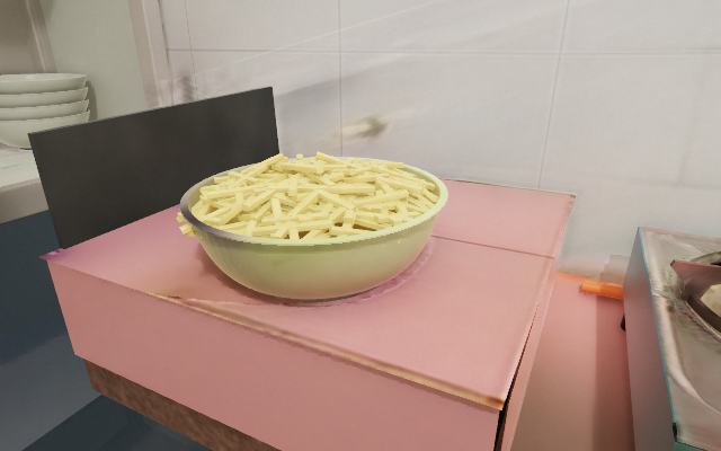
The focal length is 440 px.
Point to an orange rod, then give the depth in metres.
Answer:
(586, 284), 0.567 metres

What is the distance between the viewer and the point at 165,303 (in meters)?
0.365

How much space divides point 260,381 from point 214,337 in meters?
0.051

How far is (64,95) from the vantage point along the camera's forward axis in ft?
2.619

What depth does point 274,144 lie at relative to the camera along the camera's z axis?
0.726 metres

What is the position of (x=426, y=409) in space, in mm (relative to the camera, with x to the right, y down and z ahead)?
(41, 115, 276)

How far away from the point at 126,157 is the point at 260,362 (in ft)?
0.991

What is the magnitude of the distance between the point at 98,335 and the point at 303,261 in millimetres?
272

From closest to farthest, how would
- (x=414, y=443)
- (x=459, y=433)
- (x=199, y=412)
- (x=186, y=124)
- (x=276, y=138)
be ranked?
(x=459, y=433)
(x=414, y=443)
(x=199, y=412)
(x=186, y=124)
(x=276, y=138)

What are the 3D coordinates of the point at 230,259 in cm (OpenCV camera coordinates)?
(-9.4, 2.5, 31.8)

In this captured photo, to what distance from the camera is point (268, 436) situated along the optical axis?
1.192ft

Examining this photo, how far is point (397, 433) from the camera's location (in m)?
0.295

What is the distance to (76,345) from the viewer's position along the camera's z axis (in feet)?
1.525

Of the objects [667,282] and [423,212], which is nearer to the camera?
[423,212]

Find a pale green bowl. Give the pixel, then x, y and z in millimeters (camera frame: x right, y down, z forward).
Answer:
(330, 276), at (-21, 36, 309)

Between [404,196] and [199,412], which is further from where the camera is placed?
[199,412]

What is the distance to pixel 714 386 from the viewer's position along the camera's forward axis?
0.945ft

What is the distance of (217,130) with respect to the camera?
0.608 metres

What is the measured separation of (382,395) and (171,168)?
1.324 ft
